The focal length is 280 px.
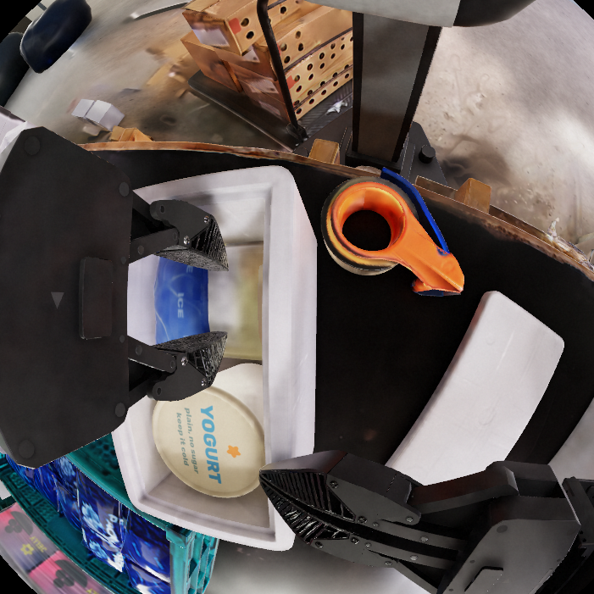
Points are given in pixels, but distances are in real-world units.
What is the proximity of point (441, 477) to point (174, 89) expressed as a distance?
218.1 cm

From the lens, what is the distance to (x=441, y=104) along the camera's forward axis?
1.063m

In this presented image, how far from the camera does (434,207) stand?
0.309m

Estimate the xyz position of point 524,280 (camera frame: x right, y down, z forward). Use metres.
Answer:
(0.309, -0.024, 0.284)

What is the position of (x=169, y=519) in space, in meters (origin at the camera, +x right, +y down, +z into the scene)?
(-0.114, 0.195, 0.168)

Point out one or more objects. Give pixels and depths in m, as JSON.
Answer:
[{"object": "black trolley", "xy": [324, 109], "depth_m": 0.993}]

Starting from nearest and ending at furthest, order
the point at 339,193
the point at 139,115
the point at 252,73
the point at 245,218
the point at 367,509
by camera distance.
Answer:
1. the point at 367,509
2. the point at 245,218
3. the point at 339,193
4. the point at 252,73
5. the point at 139,115

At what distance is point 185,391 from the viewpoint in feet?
0.416

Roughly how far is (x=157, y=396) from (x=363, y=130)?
0.736 metres

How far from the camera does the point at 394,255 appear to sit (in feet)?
0.847

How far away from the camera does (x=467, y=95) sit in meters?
1.035

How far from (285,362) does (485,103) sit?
176.5cm

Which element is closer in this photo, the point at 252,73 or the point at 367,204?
the point at 367,204

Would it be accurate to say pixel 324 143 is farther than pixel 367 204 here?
Yes

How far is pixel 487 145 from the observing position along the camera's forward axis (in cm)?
102.2

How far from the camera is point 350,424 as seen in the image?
0.320m

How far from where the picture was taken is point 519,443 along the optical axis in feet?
0.900
